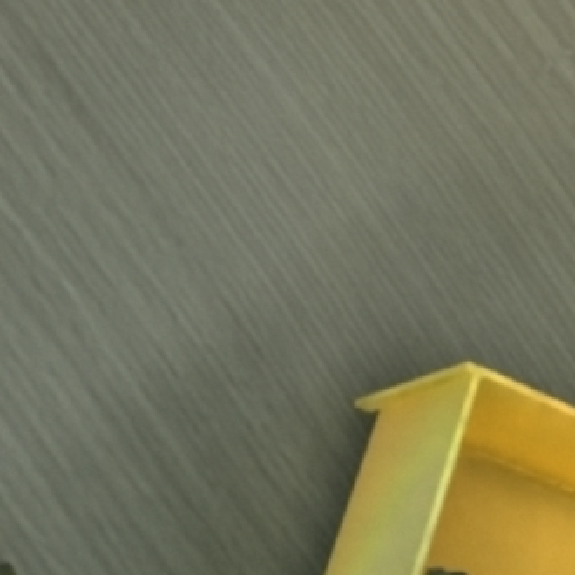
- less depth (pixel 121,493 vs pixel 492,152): Pixel 121,493
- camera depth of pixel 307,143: 26 cm
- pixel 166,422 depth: 24 cm
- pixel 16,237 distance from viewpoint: 24 cm
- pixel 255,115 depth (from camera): 26 cm
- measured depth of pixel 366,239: 26 cm
